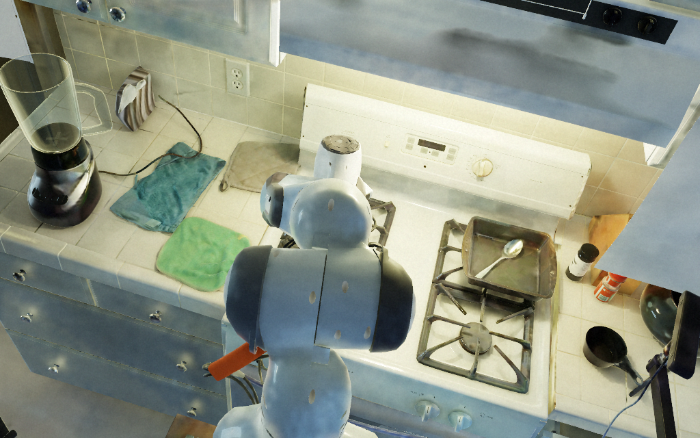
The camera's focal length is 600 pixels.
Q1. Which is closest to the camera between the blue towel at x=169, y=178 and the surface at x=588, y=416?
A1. the surface at x=588, y=416

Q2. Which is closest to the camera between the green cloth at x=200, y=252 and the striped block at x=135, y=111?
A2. the green cloth

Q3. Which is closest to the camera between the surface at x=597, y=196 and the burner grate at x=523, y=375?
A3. the burner grate at x=523, y=375

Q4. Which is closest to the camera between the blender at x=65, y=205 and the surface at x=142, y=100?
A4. the blender at x=65, y=205

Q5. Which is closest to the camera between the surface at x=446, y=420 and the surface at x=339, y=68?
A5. the surface at x=446, y=420

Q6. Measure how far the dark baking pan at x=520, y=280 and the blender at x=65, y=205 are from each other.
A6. 3.7 ft

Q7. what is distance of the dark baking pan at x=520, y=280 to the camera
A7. 4.9 ft

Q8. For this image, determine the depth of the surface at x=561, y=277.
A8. 5.1 ft

